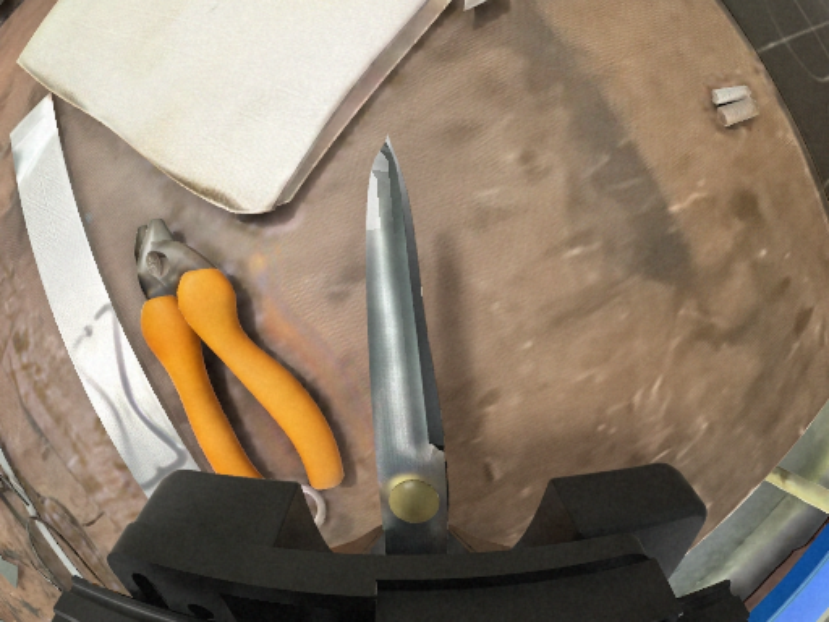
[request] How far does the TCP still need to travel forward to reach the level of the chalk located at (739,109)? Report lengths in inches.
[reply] It's 4.0 inches.
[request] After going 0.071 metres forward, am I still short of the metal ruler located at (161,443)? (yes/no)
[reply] No.
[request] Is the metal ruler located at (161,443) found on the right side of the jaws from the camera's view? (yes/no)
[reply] No.
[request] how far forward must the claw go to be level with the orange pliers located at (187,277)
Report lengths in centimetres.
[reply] 4.9 centimetres ahead.
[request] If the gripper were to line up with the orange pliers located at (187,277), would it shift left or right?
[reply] Going by the photo, left.
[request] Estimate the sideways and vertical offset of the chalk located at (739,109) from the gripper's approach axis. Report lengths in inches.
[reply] Move 8.1 inches to the right and 7.4 inches up.
